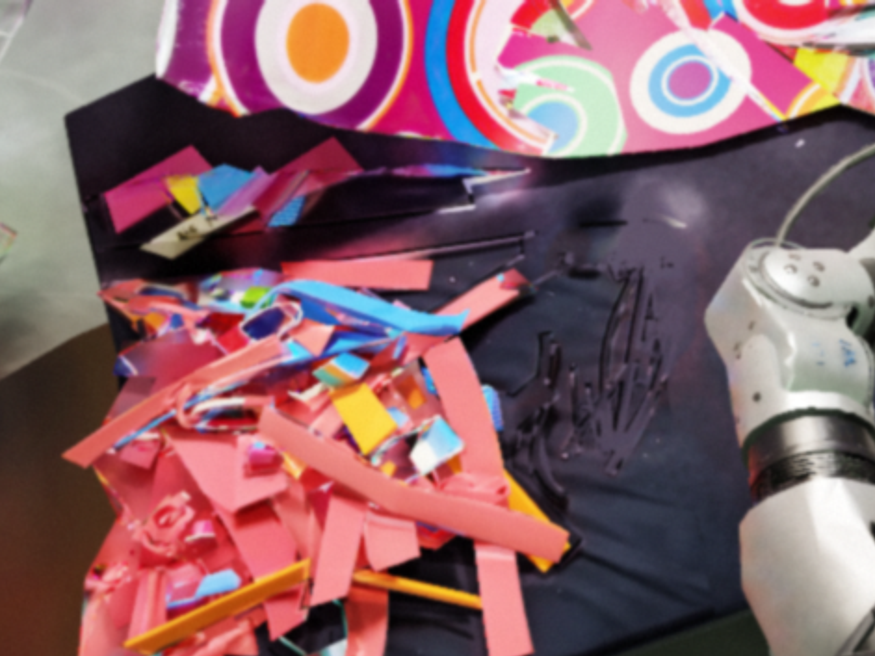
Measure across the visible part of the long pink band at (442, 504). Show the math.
Physical size ≈ 21.3 cm
Opposite edges: (258, 428), (560, 554)
Apparent size = √((560 - 258)² + (554 - 428)²) = 327 px
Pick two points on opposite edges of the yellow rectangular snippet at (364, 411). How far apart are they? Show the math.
Physical size ≈ 4.3 cm
Opposite edges: (348, 386), (382, 441)
Apparent size = √((382 - 348)² + (441 - 386)²) = 65 px
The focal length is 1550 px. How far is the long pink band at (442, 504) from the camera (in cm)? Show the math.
Distance from the camera = focal length · physical size / apparent size = 1550 · 21.3 / 327 = 101.0 cm
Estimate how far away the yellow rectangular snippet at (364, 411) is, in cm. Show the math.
Distance from the camera = focal length · physical size / apparent size = 1550 · 4.3 / 65 = 102.5 cm
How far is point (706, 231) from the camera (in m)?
0.980
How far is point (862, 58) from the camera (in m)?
0.962
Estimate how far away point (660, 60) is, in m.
1.016
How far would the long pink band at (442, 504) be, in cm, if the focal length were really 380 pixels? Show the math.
Distance from the camera = focal length · physical size / apparent size = 380 · 21.3 / 327 = 24.8 cm
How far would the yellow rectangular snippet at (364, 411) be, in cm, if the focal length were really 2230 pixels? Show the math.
Distance from the camera = focal length · physical size / apparent size = 2230 · 4.3 / 65 = 147.5 cm
